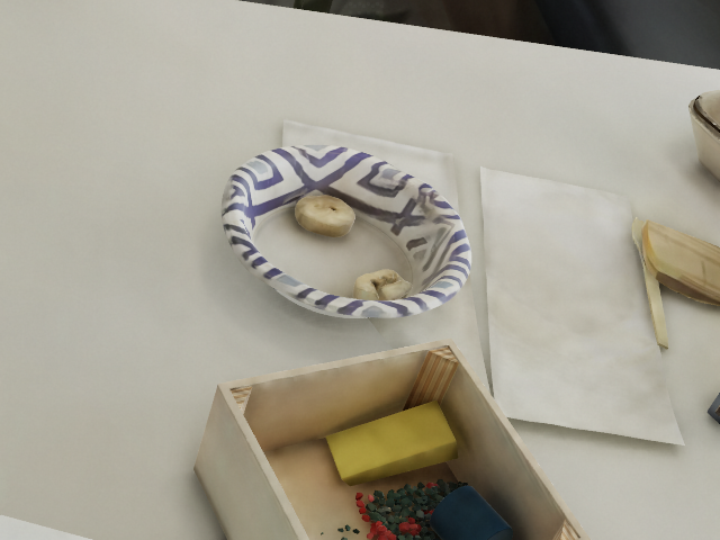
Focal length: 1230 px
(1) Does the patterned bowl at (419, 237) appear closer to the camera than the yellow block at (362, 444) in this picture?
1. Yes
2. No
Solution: 2
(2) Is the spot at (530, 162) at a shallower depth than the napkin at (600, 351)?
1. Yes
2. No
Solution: 2
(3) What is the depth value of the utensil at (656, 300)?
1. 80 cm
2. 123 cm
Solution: 1
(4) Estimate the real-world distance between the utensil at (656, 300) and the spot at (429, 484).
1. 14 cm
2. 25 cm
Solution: 2
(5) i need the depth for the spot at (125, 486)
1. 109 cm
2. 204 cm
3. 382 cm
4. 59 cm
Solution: 4
